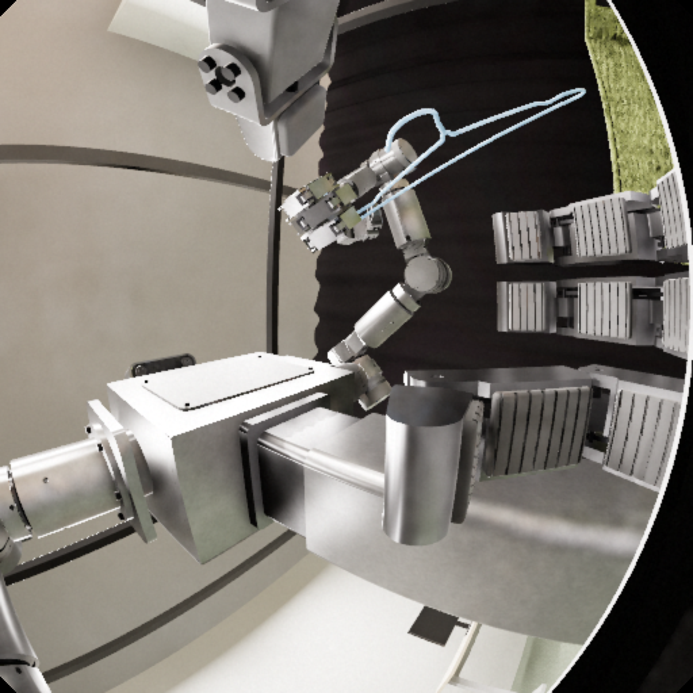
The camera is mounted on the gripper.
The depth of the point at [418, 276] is 62 centimetres.
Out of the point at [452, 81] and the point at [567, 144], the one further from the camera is the point at [452, 81].
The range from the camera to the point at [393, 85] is 124 centimetres.
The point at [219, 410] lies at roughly 34 centimetres from the camera.
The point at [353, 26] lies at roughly 98 centimetres from the camera.
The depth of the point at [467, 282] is 122 centimetres.
